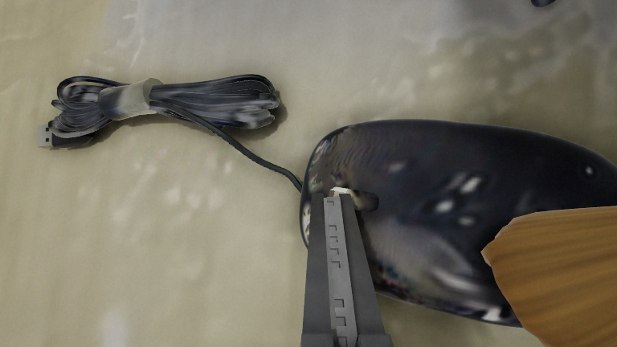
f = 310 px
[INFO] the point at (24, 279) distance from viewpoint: 6.6 in
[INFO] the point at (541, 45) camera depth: 4.6 in
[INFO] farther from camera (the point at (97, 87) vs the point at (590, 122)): The point at (97, 87)
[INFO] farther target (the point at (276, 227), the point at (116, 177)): The point at (116, 177)
